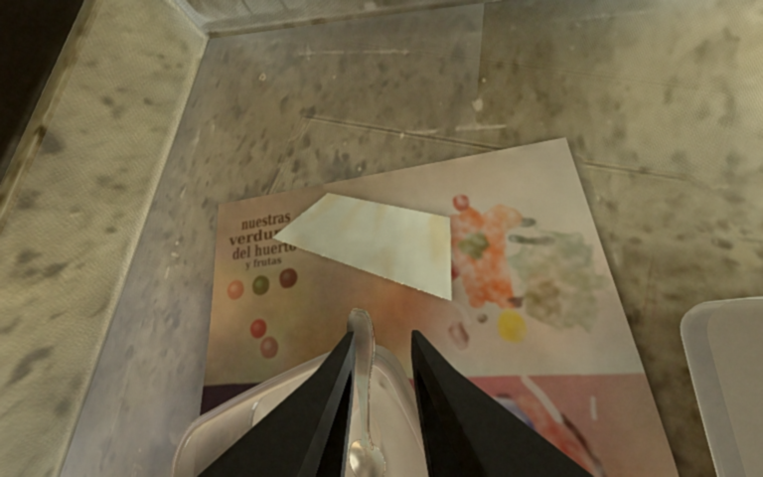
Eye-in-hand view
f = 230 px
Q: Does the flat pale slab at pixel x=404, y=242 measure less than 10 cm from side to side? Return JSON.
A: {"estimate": true}
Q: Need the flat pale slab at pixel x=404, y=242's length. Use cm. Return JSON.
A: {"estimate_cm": 12}
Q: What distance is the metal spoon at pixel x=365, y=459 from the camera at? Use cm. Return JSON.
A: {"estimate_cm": 14}
